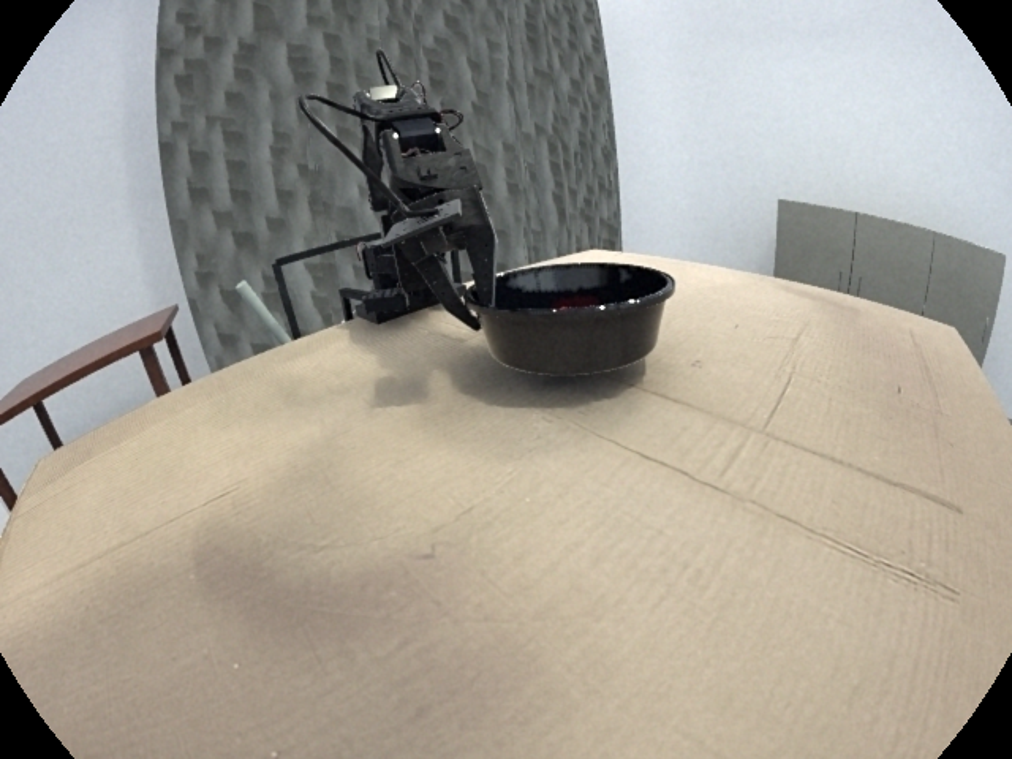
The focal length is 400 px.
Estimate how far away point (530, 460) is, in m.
0.19
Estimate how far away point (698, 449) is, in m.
0.18
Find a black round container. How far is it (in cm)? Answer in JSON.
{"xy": [535, 324], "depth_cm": 21.2}
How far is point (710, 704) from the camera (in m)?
0.07
